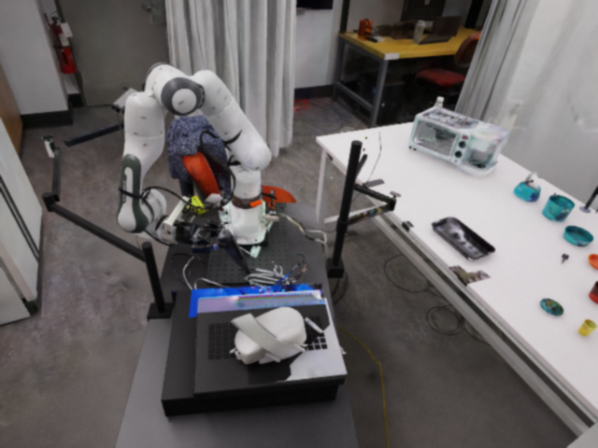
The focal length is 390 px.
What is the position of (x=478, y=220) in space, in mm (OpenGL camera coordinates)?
(791, 14, -1714)

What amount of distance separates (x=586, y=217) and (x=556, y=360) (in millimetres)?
923

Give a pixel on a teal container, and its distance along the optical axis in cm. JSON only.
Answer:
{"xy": [557, 211], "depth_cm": 171.4}

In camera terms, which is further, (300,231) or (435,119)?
(435,119)

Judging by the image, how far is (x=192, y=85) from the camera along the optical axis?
1065 millimetres

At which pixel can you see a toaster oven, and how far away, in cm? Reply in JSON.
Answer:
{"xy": [476, 136], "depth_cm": 190.7}

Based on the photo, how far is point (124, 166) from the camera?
3.694ft

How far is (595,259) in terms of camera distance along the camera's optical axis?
5.101 feet

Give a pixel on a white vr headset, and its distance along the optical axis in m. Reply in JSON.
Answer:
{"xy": [275, 340], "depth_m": 0.953}

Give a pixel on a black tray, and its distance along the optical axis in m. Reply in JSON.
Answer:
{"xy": [475, 243], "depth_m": 1.587}

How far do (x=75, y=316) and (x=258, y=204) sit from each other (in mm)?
1367

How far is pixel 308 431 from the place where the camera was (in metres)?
1.007

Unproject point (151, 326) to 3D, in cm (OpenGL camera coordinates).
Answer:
(-46.2, -32.1, -122.2)

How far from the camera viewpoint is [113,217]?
2776mm

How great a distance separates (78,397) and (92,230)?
1032 millimetres

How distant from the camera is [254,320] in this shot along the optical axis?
0.901m

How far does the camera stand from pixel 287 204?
5.830 feet

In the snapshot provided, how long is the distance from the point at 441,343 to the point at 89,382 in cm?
179.9

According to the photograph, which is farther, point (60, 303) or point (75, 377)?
point (60, 303)

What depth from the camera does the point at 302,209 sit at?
1.757 meters
